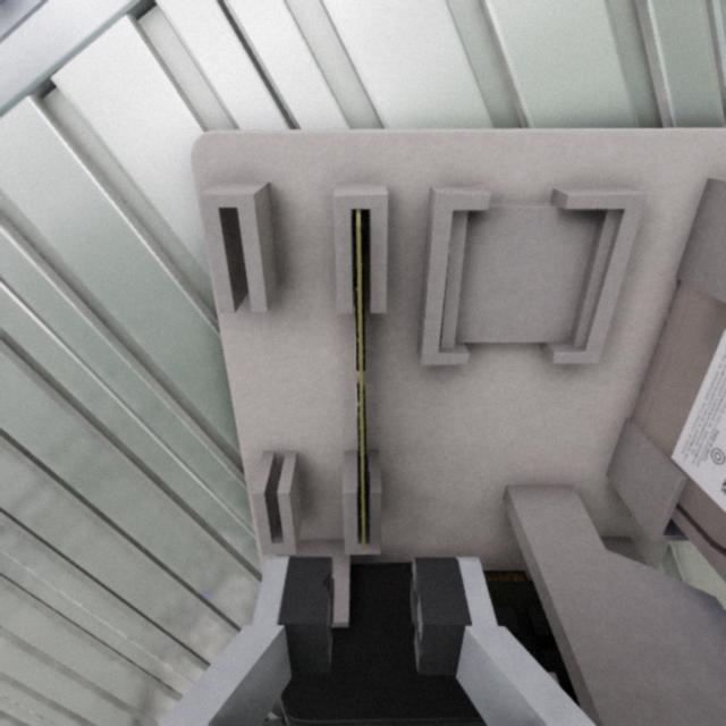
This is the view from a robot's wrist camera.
If I'm looking through this camera, how far away is the spot at pixel (380,335)?
A) 17.0 centimeters
B) 9.1 centimeters
A) 17.0 centimeters
Quick one: the spot at pixel (45,594) nearer the lens than the spot at pixel (540,118)?
A) Yes
B) No
B) No
checking depth order, the spot at pixel (140,568) or the ram stick at (362,463) nearer the camera?
A) the ram stick at (362,463)
B) the spot at pixel (140,568)
A) the ram stick at (362,463)
Need the farther of the spot at pixel (418,74) and the spot at pixel (230,526) from the camera.
A) the spot at pixel (230,526)
B) the spot at pixel (418,74)
A) the spot at pixel (230,526)
what is distance of the spot at pixel (287,263) to the camera
A) 29.8 centimeters
B) 56.9 centimeters
C) 15.6 centimeters
C) 15.6 centimeters
What's the spatial distance between the spot at pixel (140,568) and the ram stick at (362,463)?
A) 16.2 centimeters
B) 24.7 centimeters
A) 16.2 centimeters
